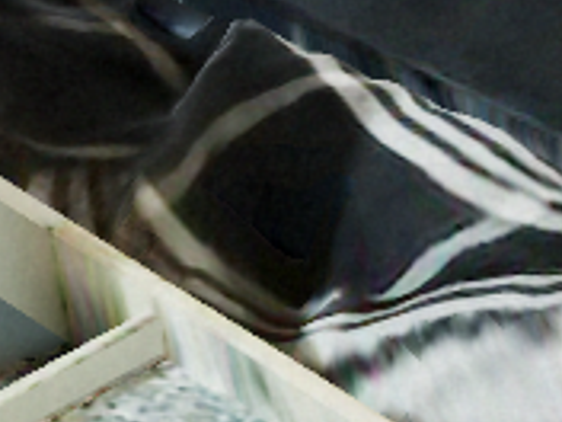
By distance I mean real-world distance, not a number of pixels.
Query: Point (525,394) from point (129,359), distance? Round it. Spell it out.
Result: seven centimetres
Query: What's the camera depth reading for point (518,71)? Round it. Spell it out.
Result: one hundred centimetres
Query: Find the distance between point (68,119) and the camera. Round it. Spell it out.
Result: one hundred two centimetres
